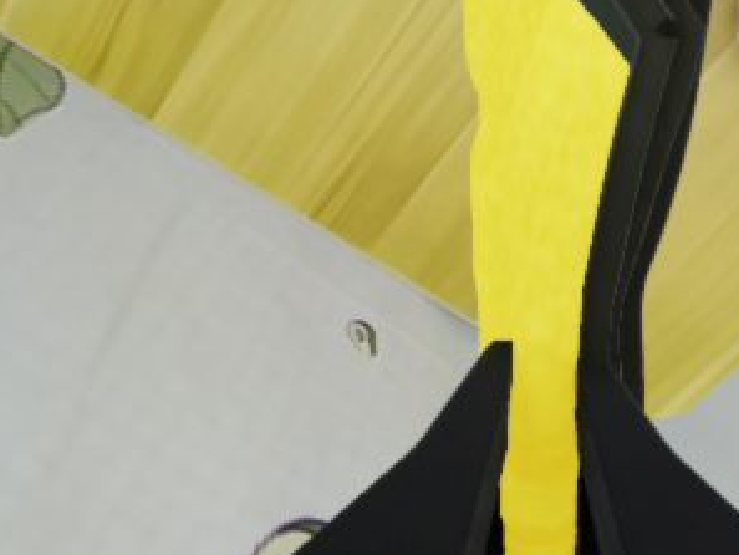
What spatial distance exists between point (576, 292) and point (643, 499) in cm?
3.8

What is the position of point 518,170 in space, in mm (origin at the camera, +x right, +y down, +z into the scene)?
(23, -16, 115)

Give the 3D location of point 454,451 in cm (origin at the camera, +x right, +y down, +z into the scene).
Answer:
(0.9, 1.6, 7.9)

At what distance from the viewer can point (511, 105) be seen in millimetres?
120

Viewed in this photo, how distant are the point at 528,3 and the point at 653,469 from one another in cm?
7.8

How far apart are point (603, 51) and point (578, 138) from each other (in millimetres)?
13

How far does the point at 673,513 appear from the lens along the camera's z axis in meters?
0.065

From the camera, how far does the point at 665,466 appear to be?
0.073 metres

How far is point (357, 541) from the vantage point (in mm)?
66

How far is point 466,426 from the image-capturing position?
0.084 meters

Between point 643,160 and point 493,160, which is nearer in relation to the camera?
point 643,160

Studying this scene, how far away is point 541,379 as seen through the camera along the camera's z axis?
101 millimetres

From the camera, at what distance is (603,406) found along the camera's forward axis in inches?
3.41

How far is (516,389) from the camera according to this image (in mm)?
102

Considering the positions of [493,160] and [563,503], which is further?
[493,160]
